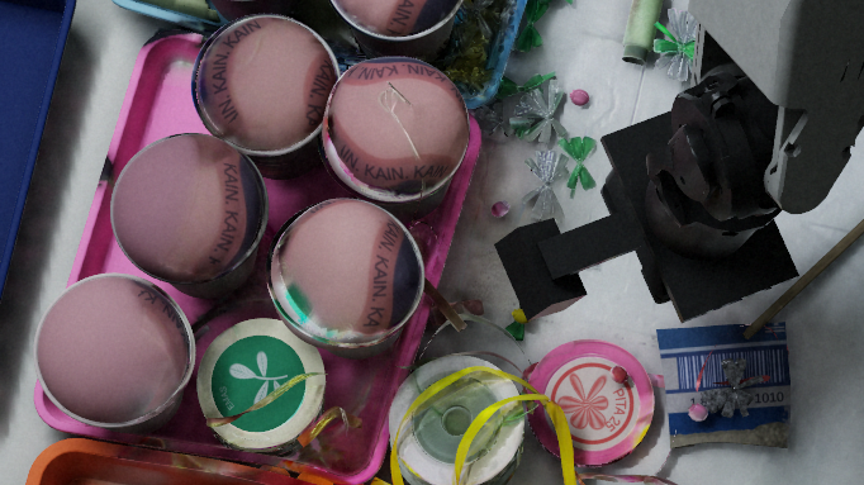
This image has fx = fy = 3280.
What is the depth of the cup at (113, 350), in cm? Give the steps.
Real size ≈ 8.2 cm
Edges: (38, 325), (191, 376)
Apparent size = √((191 - 38)² + (376 - 325)²) = 161 px
Depth = focal length × real size / apparent size = 3280 × 8.2 / 161 = 167.1 cm
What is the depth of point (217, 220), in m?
1.650
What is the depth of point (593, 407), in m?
1.739
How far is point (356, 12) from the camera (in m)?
1.701
